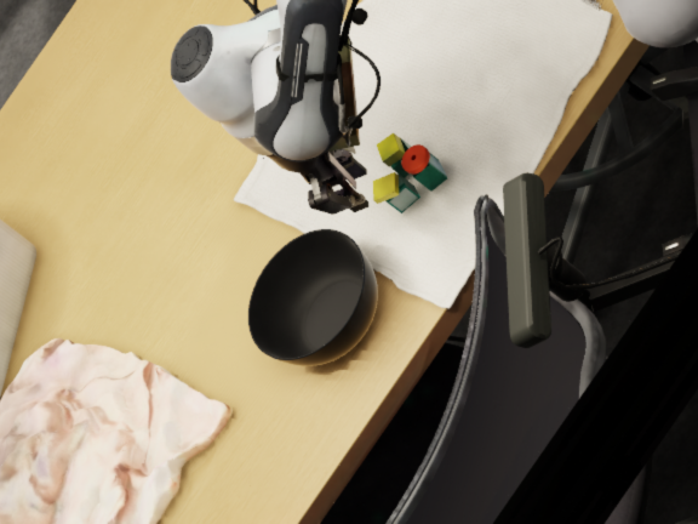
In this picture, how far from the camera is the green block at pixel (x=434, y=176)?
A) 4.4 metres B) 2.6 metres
A)
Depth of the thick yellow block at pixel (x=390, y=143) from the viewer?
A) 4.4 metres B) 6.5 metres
A)
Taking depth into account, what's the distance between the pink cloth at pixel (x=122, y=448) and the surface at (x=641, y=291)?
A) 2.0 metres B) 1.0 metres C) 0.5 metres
B)
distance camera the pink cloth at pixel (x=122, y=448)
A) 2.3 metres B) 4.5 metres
B)
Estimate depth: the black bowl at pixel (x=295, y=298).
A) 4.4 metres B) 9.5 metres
A)
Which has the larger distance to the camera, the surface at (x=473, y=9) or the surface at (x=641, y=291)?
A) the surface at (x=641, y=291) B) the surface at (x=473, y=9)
B)
